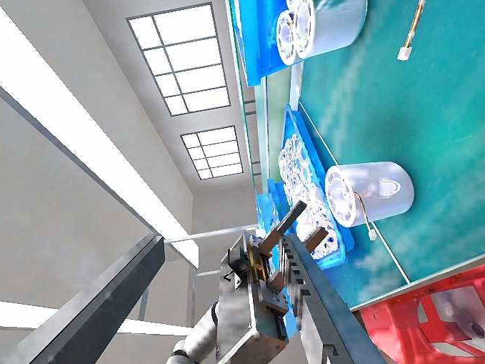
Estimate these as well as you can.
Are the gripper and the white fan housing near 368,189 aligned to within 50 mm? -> no
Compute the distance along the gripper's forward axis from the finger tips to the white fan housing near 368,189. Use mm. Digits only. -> 81
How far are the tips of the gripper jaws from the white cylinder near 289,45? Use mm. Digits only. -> 293
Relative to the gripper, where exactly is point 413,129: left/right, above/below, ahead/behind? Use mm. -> right 145, up 56, forward 84
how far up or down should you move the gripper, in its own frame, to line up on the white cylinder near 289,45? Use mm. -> up 181
